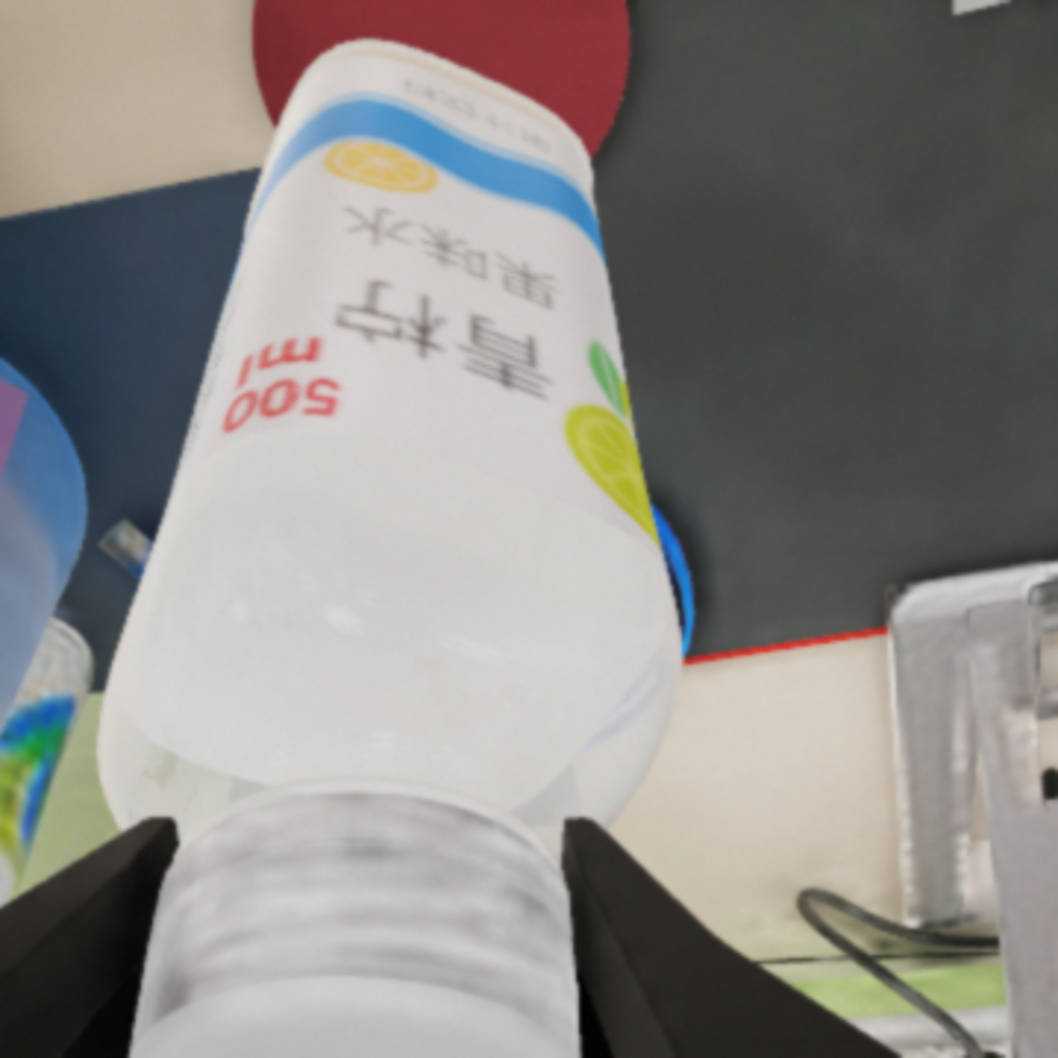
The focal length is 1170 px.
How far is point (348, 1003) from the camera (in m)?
0.09
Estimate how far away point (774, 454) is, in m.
0.35
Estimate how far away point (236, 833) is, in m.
0.10
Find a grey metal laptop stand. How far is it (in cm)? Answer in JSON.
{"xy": [944, 639], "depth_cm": 39.0}
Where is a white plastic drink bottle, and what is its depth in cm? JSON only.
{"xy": [504, 671], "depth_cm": 10.9}
